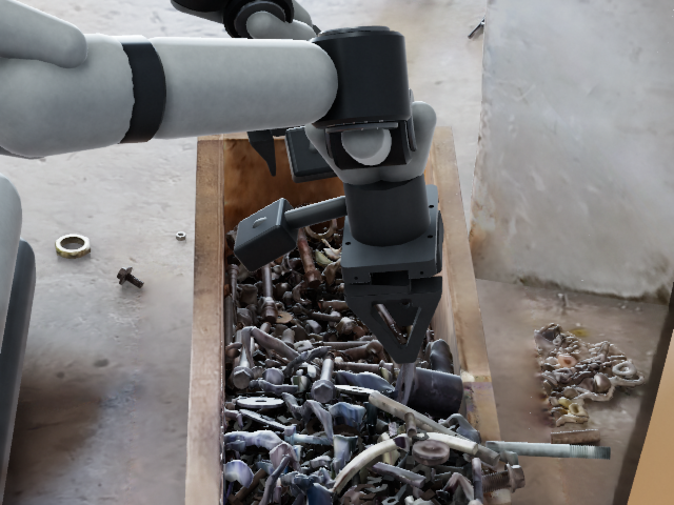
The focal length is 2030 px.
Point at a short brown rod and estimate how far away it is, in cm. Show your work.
Pixel: (582, 438)
Endpoints: (549, 439), (600, 435)
Size in pixels = sqrt((600 - 549)^2 + (439 - 435)^2) = 51 px
Actual size: about 4.6 cm
Distance from the camera = focal length * actual size / size in pixels = 2030 * 4.6 / 51 = 183.1 cm
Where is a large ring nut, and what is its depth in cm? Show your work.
Pixel: (72, 254)
Endpoints: (54, 246), (90, 246)
Size in pixels = 90 - 54 = 36 px
Actual size: about 3.6 cm
Distance from the camera = focal length * actual size / size in pixels = 2030 * 3.6 / 36 = 203.0 cm
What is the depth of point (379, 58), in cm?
125.8
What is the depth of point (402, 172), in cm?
136.7
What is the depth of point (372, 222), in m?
1.385
